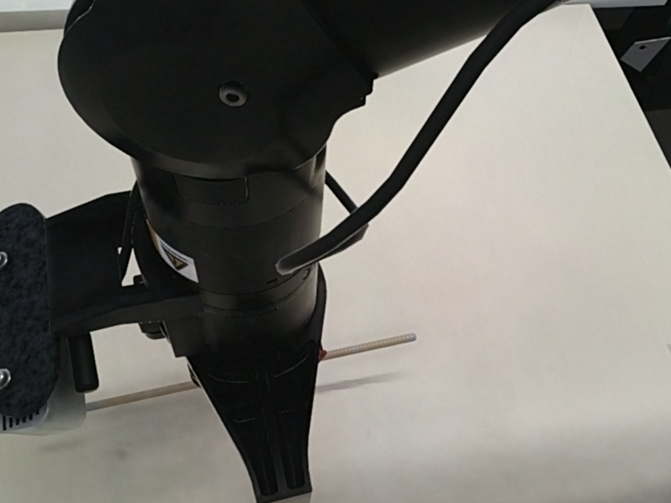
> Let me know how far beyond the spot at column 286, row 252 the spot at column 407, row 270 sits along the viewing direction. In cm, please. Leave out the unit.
22.5
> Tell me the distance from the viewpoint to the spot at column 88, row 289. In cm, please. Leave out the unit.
24.1
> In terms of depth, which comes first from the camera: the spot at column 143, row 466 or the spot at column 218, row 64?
spot at column 218, row 64
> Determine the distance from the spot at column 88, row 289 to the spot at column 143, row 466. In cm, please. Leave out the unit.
16.5
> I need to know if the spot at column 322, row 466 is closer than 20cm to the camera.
No.
